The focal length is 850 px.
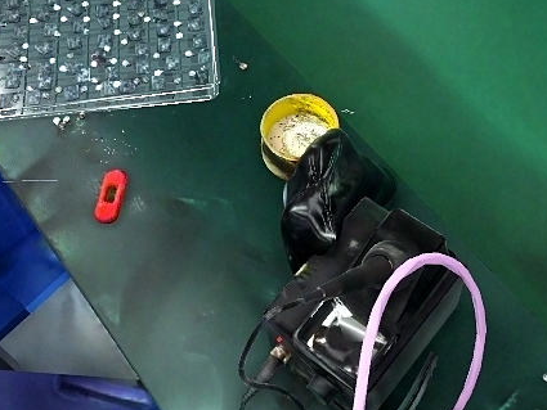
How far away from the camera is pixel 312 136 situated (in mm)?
900

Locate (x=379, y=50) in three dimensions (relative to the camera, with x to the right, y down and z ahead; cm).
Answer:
(12.1, -17.7, 96.8)

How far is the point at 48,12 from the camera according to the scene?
3.355 ft

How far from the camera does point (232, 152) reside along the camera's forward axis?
0.918 meters

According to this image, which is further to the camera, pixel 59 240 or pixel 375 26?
pixel 375 26

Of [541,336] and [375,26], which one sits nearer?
[541,336]

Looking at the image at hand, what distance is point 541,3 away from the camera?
3.224 ft

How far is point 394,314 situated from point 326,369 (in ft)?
0.232

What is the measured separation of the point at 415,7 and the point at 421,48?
0.062 m

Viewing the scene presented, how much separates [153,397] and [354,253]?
23.1cm

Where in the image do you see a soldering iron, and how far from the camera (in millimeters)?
[373,271], 635 millimeters

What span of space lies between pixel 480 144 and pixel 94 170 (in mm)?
413

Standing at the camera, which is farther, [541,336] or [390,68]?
[390,68]

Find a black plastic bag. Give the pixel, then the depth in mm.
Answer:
(317, 228), 736 mm

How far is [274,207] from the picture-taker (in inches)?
34.69

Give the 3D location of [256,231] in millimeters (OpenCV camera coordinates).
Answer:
(-17, 27, 869)

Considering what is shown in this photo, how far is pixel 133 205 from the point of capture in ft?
2.943

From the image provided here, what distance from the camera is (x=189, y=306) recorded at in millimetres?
837

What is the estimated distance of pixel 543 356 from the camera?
2.565ft
